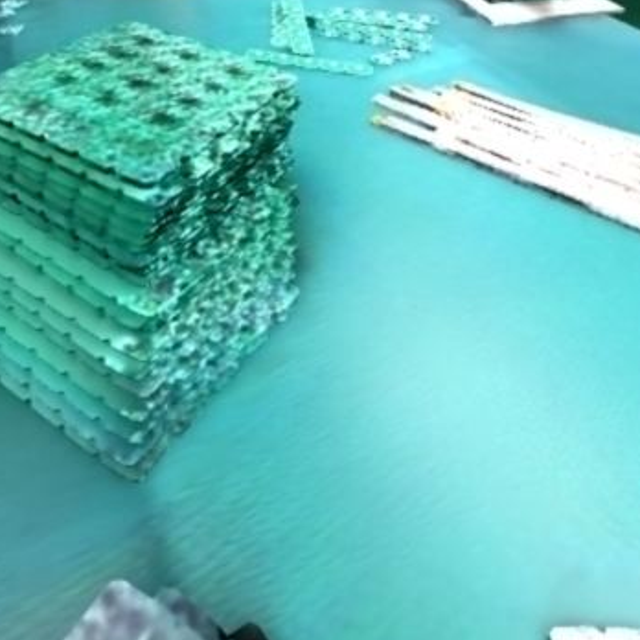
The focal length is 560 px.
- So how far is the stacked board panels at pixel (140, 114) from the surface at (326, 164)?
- Around 7.6 in, point to point.
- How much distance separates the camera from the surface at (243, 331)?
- Approximately 13.7 in.
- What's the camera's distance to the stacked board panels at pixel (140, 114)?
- Its depth is about 12.8 in.
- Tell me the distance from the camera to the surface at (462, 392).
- Around 13.6 in.
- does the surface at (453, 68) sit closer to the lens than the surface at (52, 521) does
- No
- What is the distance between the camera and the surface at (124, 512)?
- It's roughly 11.1 in from the lens.
